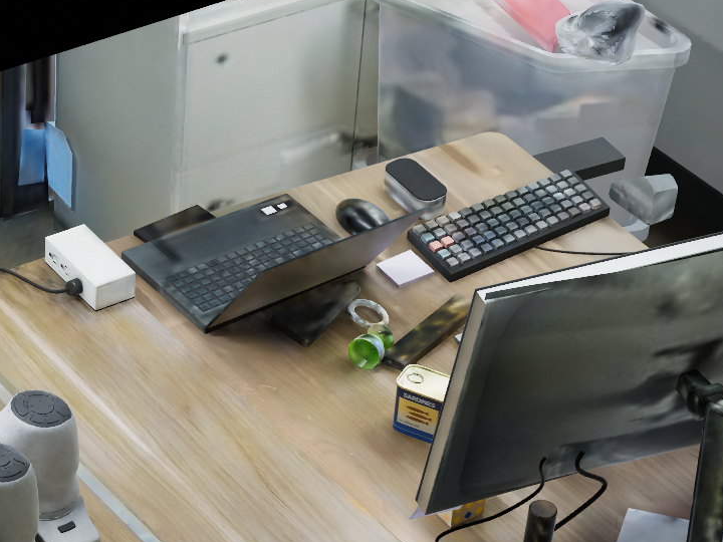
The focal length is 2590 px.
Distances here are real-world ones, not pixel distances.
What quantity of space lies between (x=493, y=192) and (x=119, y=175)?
1.165m

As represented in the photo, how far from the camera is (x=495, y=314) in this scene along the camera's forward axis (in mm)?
3052

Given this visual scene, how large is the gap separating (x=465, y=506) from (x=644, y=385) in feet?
1.076

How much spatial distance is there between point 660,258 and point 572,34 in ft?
4.380

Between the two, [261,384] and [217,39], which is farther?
[217,39]

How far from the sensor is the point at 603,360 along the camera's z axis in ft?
10.414

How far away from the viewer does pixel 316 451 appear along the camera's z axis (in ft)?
11.581

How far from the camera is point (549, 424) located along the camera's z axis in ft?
10.581

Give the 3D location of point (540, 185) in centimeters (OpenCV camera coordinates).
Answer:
(28.2, -13.5, 406.3)

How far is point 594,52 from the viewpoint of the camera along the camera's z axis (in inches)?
173.86

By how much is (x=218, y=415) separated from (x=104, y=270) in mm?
310

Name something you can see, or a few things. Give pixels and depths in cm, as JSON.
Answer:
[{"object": "white power box", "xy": [98, 267], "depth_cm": 368.6}, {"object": "green small cup", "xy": [373, 347], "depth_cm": 370.0}, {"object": "silver dock", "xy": [405, 189], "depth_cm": 399.6}, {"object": "dark mottled bar", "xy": [401, 352], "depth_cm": 369.7}, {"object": "marbled ring", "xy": [351, 304], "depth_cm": 378.9}, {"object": "black laptop", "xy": [251, 242], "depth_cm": 388.5}]

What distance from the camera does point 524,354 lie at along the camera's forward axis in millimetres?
3121

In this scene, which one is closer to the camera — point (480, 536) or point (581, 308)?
point (581, 308)

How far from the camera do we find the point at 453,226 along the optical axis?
394.7 centimetres

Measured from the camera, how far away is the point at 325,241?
12.794ft

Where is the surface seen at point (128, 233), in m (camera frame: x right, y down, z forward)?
(-0.457, -0.074, 5.059)
